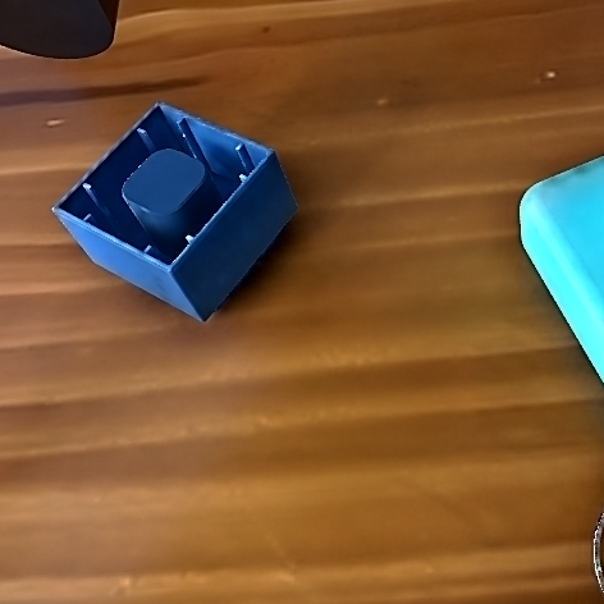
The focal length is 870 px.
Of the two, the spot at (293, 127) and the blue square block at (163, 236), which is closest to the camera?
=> The blue square block at (163, 236).
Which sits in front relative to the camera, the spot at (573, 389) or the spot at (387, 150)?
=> The spot at (573, 389).
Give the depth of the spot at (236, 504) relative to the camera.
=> 162 mm.
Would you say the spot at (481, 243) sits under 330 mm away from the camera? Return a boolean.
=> True
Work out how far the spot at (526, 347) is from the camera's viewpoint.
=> 162 mm.
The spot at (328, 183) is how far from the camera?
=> 195 mm.
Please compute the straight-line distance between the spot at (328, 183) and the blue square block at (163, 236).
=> 40 mm.
